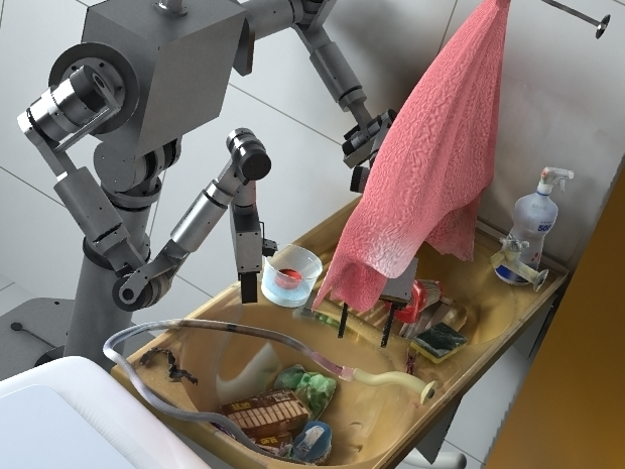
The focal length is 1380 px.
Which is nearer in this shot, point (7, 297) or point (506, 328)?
point (506, 328)

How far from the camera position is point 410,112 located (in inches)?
86.02

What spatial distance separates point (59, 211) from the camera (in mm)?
3675

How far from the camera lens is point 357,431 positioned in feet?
8.501

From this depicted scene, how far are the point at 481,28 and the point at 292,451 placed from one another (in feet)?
2.925

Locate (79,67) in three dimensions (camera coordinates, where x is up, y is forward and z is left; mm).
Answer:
(299, 2460, 417)

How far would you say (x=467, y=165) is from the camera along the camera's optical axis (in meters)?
2.323

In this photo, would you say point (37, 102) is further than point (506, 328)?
No

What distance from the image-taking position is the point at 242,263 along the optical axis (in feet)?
7.746

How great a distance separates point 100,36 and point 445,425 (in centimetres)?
97.6

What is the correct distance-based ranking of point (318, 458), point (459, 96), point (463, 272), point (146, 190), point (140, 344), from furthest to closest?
point (140, 344) → point (463, 272) → point (146, 190) → point (318, 458) → point (459, 96)

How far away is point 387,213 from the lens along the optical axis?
224.7 centimetres

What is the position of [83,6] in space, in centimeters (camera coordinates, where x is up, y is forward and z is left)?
(55.8, 337.2, 56.2)

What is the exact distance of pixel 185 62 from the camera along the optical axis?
258.8 cm

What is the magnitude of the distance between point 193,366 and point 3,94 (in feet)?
4.572

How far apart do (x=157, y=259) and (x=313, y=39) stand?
2.703 ft

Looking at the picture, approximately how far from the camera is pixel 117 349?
301.2 centimetres
